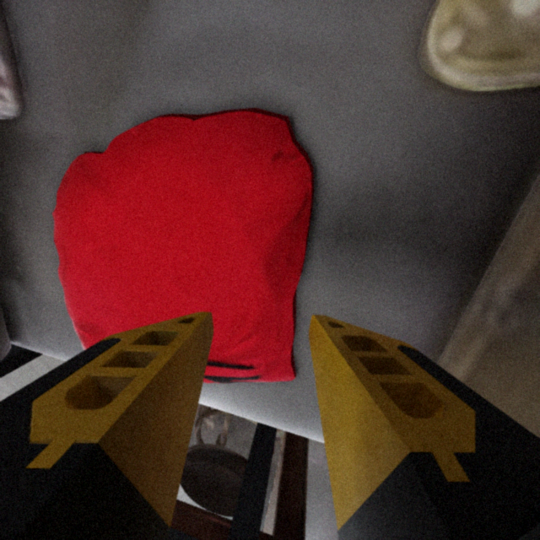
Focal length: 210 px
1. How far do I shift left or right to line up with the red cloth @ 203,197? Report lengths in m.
Left by 0.042 m.
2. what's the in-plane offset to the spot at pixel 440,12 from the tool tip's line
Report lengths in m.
Right by 0.094 m, up by 0.130 m.
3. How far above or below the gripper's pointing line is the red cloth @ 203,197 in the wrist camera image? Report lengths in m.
Up by 0.038 m.
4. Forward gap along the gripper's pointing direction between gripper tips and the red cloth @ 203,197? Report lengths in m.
Around 0.083 m.
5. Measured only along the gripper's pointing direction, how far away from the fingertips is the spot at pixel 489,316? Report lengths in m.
Around 0.013 m.
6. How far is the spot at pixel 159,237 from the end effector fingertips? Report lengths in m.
Around 0.117 m.
